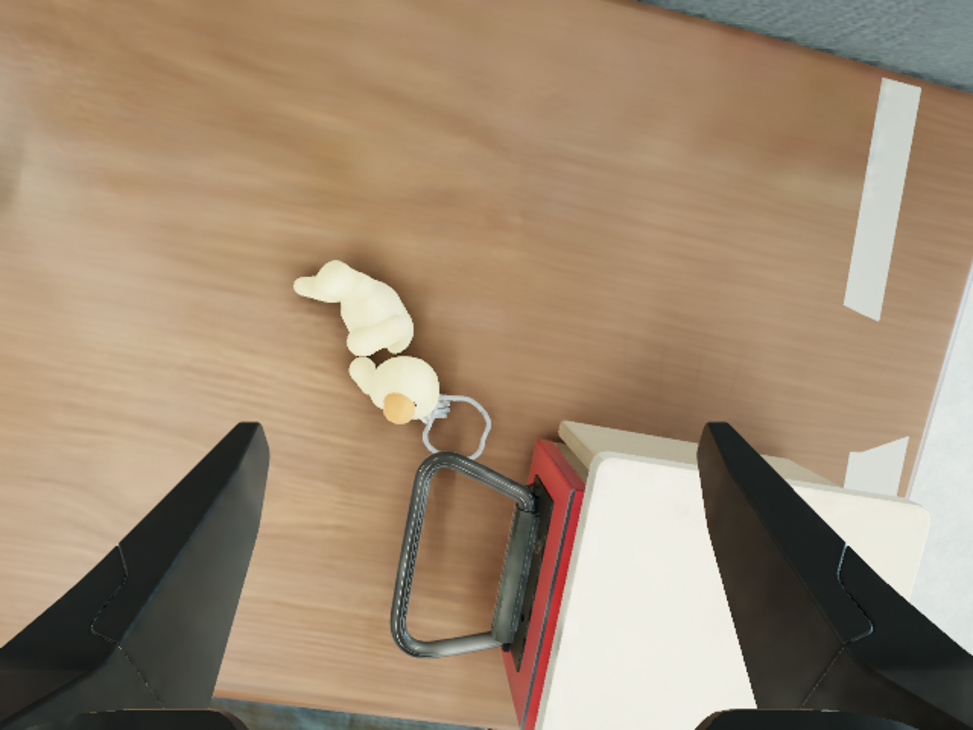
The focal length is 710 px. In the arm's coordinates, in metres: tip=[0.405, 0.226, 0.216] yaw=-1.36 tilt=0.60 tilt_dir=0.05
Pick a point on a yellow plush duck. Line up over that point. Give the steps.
Yellow plush duck: at (354, 289)
Spot straight below the gripper: (437, 329)
Offset right in the picture ≈ -0.039 m
Offset up in the picture ≈ 0.022 m
Picture right, in the arm's axes = (cos(yaw), sin(yaw)) = (cos(-1.36), sin(-1.36)) = (0.209, -0.978)
Picture up, in the arm's axes = (-sin(yaw), cos(yaw)) = (0.978, 0.209)
Move = offset right · picture right + offset up · picture up = -0.039 · (0.209, -0.978) + 0.022 · (0.978, 0.209) = (0.013, 0.043) m
New position = tip + move = (0.405, 0.226) + (0.013, 0.043) = (0.418, 0.269) m
Distance to move = √(0.013² + 0.043²) = 0.045 m
Lined up before moving (within 0.02 m)? 0.045 ≥ 0.02, so no
